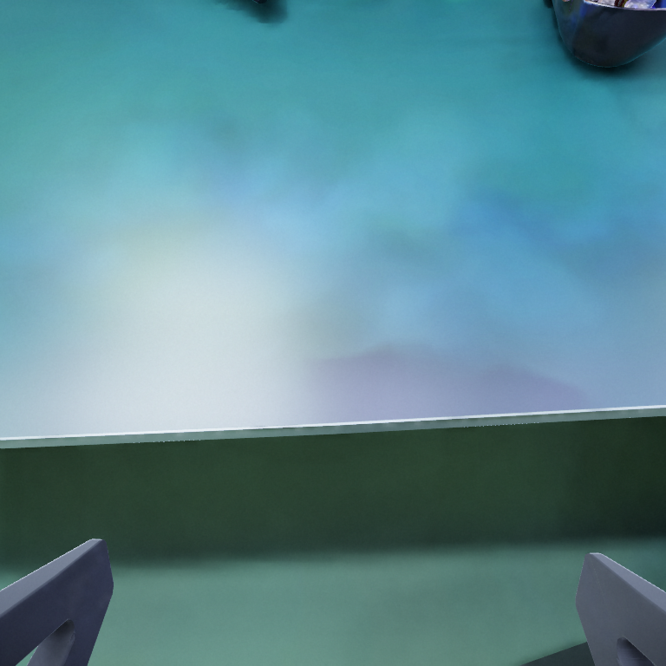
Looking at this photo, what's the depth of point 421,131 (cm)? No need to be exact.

Close to 32 centimetres.

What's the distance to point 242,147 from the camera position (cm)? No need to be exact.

Point 242,147 sits about 31 centimetres away.

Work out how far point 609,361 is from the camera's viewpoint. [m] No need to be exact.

0.26 metres or so.

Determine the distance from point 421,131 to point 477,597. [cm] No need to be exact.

~87 centimetres

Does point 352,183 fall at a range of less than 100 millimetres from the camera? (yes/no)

No

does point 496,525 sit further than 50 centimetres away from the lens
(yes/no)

Yes

